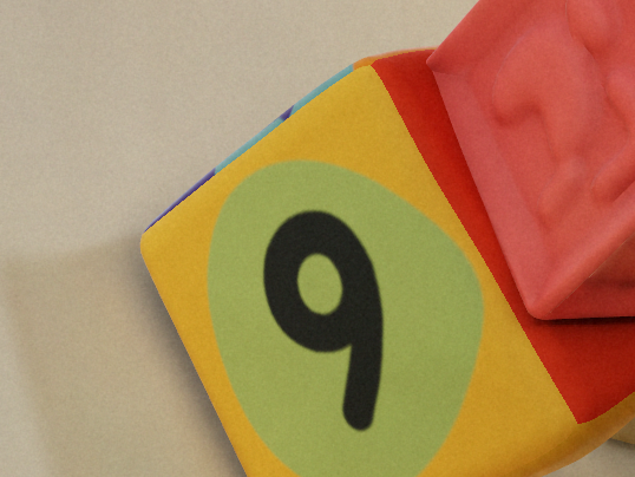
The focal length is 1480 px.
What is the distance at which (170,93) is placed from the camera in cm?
35.5

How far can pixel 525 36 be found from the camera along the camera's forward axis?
25.1cm

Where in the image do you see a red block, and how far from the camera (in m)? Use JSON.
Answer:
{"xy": [633, 60], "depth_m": 0.233}

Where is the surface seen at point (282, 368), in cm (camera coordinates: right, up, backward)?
(-0.7, -2.5, -28.6)

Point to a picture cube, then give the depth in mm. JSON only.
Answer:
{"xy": [328, 213], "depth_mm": 270}

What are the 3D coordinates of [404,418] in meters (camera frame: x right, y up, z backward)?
(0.016, -0.033, -0.268)

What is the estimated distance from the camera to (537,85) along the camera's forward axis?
0.247 meters

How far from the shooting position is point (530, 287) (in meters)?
0.248

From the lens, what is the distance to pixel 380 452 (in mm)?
273

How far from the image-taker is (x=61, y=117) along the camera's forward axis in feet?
1.091

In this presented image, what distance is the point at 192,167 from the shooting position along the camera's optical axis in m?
0.346

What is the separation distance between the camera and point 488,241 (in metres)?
0.252
